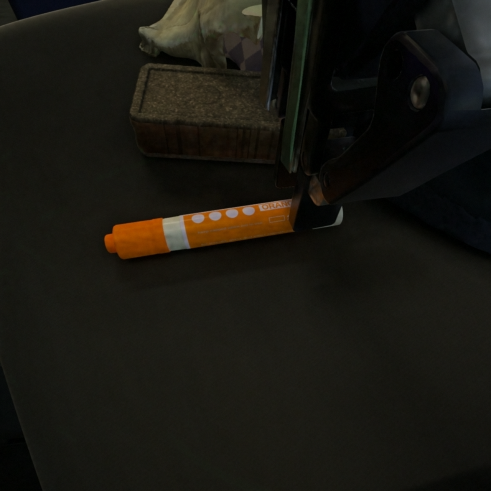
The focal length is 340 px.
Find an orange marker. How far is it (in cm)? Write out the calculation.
Location: (238, 222)
Opposite edges: (226, 208), (231, 241)
Size in the image = √((231 − 226)² + (241 − 208)²) = 33 px
Physical size ≈ 1.7 cm
Distance from the camera = focal length × physical size / size in the image = 340 × 1.7 / 33 = 17.5 cm
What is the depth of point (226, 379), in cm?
15.1
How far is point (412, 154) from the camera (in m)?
0.07
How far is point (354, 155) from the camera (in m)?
0.09
